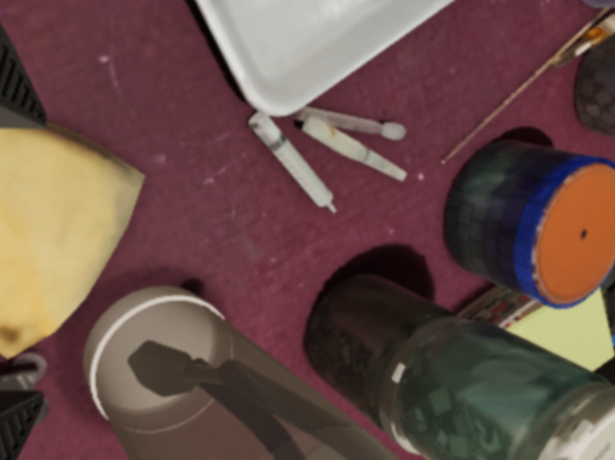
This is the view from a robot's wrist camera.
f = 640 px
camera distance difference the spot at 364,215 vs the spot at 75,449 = 81 mm
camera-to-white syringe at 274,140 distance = 435 mm
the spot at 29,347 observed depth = 398 mm
